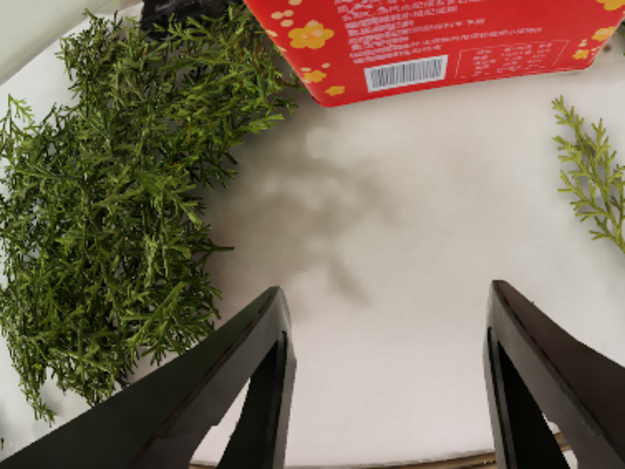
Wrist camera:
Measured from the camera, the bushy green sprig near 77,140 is 23.0 cm away.
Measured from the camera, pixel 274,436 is 8.7 cm away.
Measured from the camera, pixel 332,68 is 17.8 cm away.
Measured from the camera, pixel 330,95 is 20.4 cm away.
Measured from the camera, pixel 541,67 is 18.4 cm away.
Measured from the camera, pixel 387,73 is 18.7 cm away.
